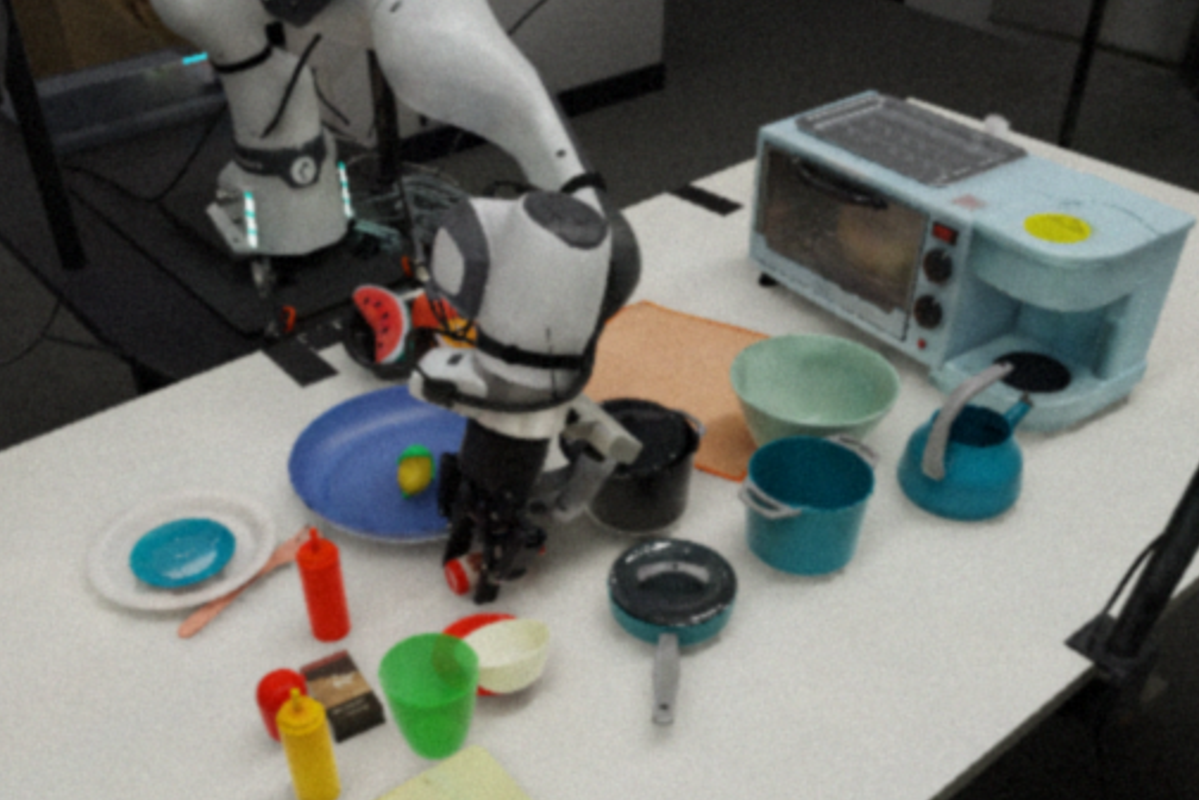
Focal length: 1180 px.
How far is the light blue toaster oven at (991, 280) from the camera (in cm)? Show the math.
Real size ≈ 47.1 cm
Edges: (752, 199), (1153, 335)
Apparent size = √((1153 − 752)² + (335 − 199)²) = 423 px
Distance from the camera = focal length × real size / apparent size = 1180 × 47.1 / 423 = 131.4 cm
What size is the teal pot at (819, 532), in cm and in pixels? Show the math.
Real size ≈ 13.6 cm
Edges: (785, 573), (818, 438)
Apparent size = √((818 − 785)² + (573 − 438)²) = 139 px
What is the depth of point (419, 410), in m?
1.272
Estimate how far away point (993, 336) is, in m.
1.307
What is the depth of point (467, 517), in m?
1.070
